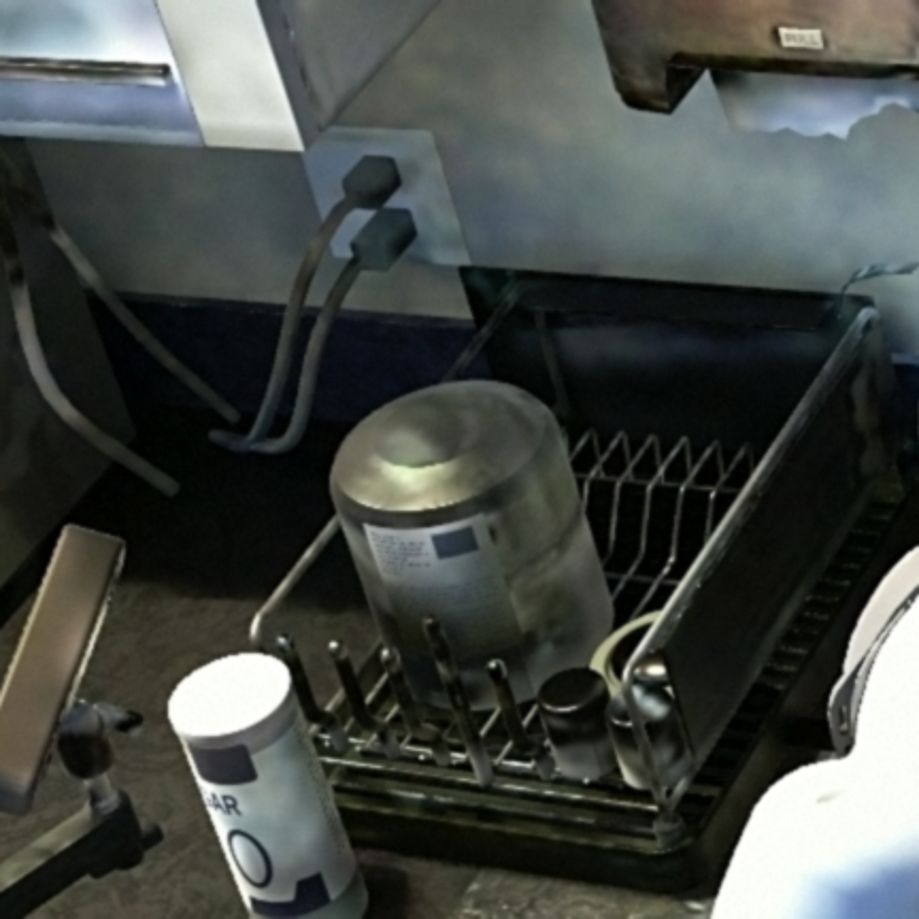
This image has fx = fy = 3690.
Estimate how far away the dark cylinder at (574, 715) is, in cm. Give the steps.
Physical size ≈ 6.9 cm
Edges: (569, 668), (583, 780)
Apparent size = sqrt((583 - 569)^2 + (780 - 668)^2) = 113 px
Depth = focal length * physical size / apparent size = 3690 * 6.9 / 113 = 225.3 cm
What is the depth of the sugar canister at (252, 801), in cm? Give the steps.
Physical size ≈ 7.3 cm
Edges: (210, 817), (325, 776)
Apparent size = sqrt((325 - 210)^2 + (817 - 776)^2) = 122 px
Depth = focal length * physical size / apparent size = 3690 * 7.3 / 122 = 220.8 cm
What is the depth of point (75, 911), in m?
2.371
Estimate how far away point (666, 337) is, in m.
2.543
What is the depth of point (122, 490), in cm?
276.2
